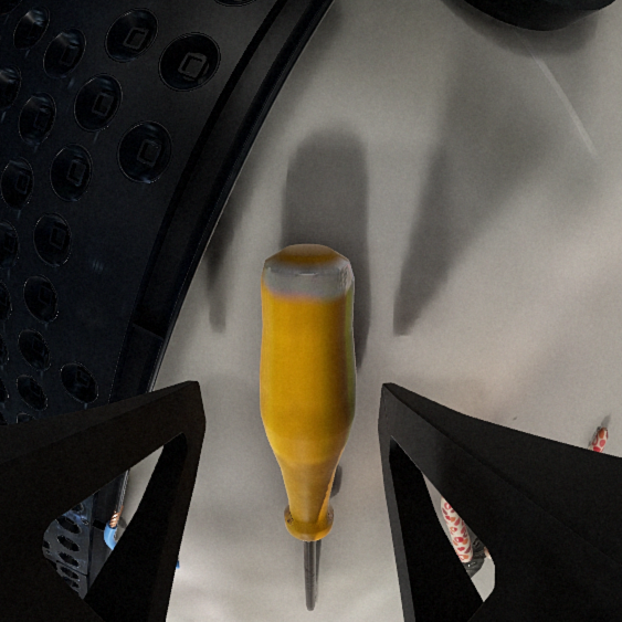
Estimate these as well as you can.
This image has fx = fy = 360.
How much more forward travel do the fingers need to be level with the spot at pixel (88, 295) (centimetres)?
0.5
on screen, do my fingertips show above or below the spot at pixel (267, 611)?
above
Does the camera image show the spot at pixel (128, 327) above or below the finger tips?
above
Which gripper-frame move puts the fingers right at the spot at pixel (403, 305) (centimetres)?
3.0 to the right, 2.1 up and 1.5 forward
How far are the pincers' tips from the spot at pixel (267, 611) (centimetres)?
17.5
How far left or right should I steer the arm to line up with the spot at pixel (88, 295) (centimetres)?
5.5 to the left
